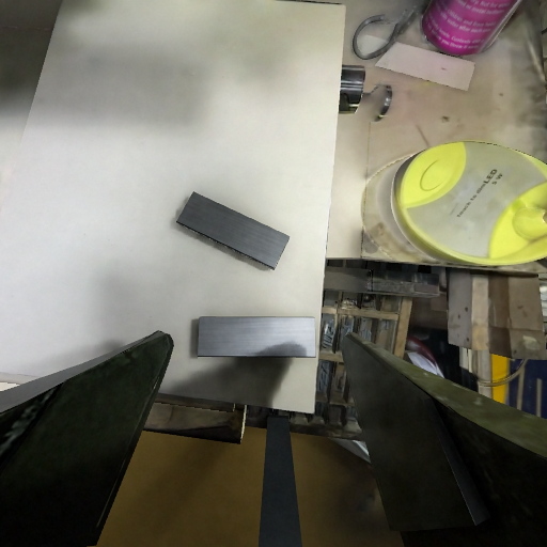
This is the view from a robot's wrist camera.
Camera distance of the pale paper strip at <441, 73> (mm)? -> 295 millimetres
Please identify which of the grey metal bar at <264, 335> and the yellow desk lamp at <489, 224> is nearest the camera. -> the grey metal bar
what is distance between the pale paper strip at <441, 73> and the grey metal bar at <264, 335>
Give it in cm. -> 40.9 centimetres
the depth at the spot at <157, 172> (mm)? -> 156 millimetres
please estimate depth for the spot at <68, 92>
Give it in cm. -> 16.5 centimetres
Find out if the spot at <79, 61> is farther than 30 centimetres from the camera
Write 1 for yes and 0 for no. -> 0
